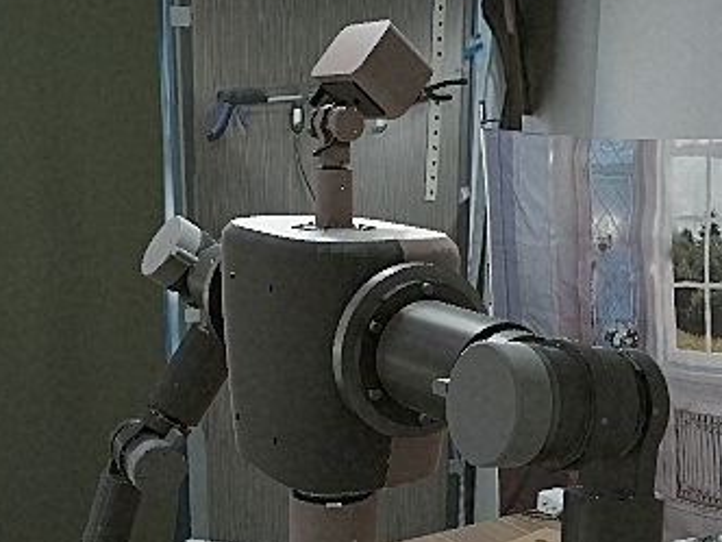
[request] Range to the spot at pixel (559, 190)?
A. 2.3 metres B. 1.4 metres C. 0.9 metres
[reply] A
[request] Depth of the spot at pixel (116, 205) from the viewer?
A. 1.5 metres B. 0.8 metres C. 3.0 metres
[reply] C
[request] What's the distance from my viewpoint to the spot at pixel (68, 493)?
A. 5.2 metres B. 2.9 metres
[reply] B
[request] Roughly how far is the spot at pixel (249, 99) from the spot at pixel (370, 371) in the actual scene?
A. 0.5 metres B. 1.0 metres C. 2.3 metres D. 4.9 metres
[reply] C
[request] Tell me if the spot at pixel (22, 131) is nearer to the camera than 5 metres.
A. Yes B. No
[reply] A
